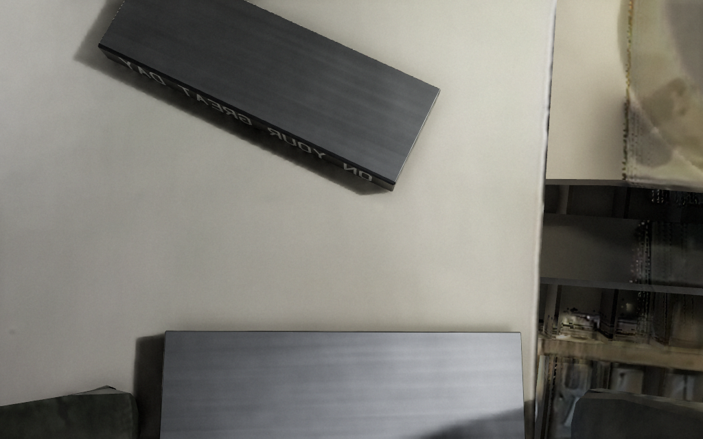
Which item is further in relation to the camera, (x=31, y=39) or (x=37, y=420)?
(x=31, y=39)

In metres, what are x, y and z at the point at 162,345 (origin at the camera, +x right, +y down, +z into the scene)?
(-0.039, 0.026, 0.131)

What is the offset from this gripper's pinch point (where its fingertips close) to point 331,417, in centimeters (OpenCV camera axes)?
(-0.4, 0.7, 0.1)

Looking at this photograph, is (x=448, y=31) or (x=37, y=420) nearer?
(x=37, y=420)

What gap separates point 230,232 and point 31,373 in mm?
49

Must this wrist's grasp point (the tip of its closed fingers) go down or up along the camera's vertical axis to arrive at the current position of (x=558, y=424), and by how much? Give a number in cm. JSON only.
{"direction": "down", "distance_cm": 11.9}

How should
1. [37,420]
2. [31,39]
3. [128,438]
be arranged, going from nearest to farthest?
[37,420] < [128,438] < [31,39]

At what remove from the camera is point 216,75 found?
135 millimetres

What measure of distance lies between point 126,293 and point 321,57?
0.06m

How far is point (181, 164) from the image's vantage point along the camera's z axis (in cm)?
13.8

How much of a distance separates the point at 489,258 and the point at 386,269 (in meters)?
0.02

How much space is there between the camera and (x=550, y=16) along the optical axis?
145 mm

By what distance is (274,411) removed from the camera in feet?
0.40

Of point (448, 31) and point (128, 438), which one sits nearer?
point (128, 438)

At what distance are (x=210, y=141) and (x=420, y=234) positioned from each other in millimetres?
50

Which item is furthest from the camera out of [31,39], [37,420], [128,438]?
[31,39]

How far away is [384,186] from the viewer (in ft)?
0.44

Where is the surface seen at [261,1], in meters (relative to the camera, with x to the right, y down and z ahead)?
(-0.020, -0.049, 0.145)

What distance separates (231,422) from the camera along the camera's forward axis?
123 mm

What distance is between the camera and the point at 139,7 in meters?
0.14

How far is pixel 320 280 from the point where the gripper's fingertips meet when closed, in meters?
0.02

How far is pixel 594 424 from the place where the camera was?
0.11m

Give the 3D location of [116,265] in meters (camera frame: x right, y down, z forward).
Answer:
(-0.049, 0.010, 0.134)

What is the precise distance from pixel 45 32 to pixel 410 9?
3.24 inches

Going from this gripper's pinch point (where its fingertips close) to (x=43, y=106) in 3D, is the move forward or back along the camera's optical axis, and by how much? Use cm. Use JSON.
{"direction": "forward", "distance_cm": 1.9}

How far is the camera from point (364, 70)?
0.445 feet
